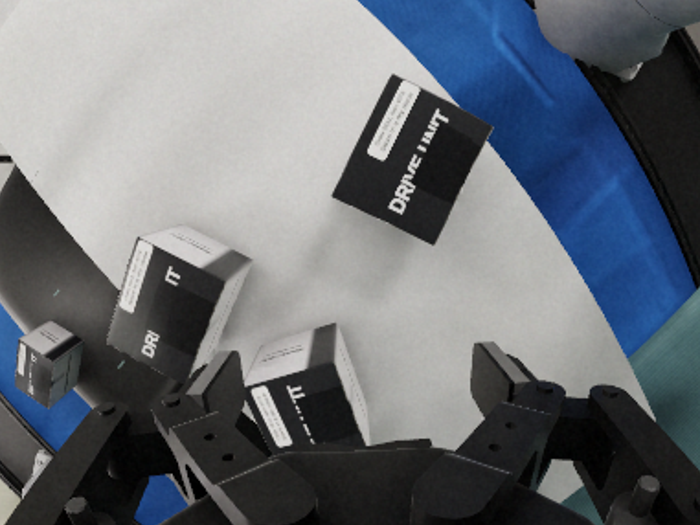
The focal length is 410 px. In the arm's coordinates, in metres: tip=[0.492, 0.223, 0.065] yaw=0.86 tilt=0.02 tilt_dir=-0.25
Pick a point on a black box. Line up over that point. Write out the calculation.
Black box: at (412, 173)
Spot straight below the gripper: (352, 305)
Gap right in the image ≈ 0.024 m
Gap up in the image ≈ 0.070 m
Image right, in the arm's axes = (cos(yaw), sin(yaw)) = (cos(0.86), sin(0.86)) = (0.652, 0.758)
Image up, in the arm's axes = (-sin(yaw), cos(yaw)) = (-0.758, 0.652)
Move = gap right × image right + gap up × image up = 0.024 × (0.652, 0.758) + 0.070 × (-0.758, 0.652) = (-0.037, 0.064) m
Goal = tip + move = (0.492, 0.223) + (-0.037, 0.064) = (0.455, 0.287) m
Distance to move = √((-0.037)² + 0.064²) = 0.074 m
Lined up before the move (within 0.02 m)? 0.074 ≥ 0.02, so no
